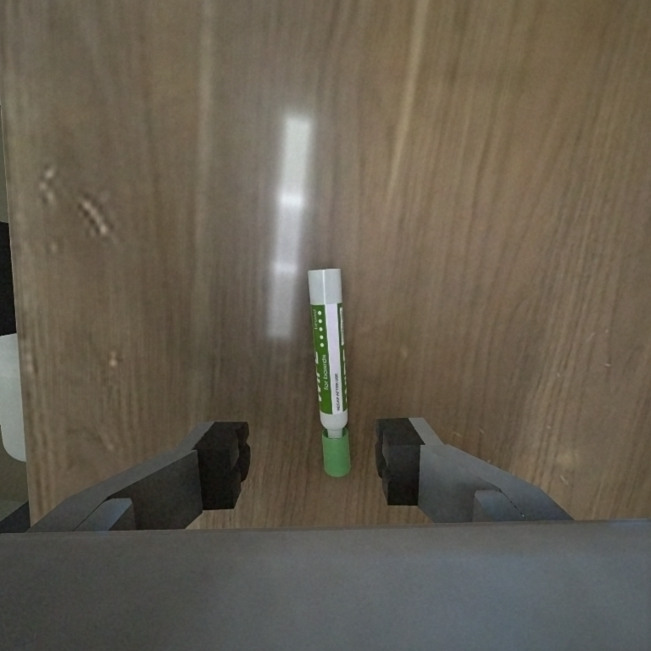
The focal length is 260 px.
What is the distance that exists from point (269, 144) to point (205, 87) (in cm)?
4.2

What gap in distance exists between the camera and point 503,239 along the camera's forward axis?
154 millimetres

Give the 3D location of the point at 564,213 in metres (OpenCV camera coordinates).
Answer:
(0.138, -0.065, 0.152)

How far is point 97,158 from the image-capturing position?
143 mm

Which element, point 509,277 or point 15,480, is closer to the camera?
point 509,277

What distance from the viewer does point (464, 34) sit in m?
0.137

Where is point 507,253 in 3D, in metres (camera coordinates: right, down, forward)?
(0.107, -0.043, 0.155)

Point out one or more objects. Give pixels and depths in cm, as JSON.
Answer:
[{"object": "green cap", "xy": [333, 468], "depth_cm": 15.8}]

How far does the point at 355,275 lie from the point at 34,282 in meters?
0.187

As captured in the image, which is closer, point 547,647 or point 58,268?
point 547,647

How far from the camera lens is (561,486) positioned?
181 mm

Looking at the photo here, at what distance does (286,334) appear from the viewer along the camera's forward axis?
0.161 metres

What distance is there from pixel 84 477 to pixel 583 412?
1.083 feet

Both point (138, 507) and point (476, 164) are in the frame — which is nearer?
point (138, 507)

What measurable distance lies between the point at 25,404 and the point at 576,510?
37.2 centimetres

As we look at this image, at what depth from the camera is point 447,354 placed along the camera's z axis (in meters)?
0.165

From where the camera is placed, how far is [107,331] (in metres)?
0.158

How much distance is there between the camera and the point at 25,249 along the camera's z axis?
150 millimetres
